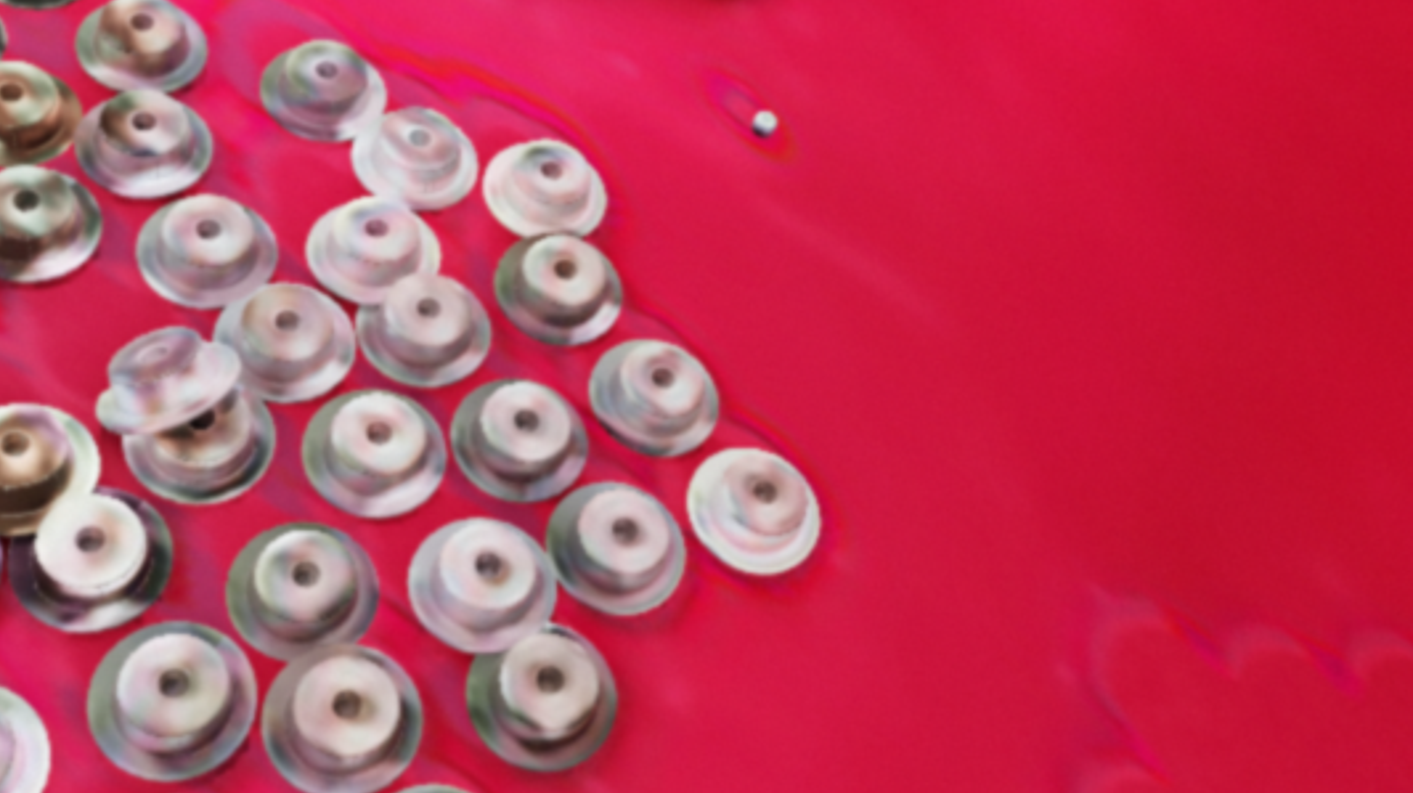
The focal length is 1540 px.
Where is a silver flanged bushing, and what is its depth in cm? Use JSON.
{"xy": [428, 152], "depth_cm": 40.4}
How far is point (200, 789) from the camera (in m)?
0.313
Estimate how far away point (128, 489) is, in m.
0.344
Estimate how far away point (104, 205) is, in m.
0.384
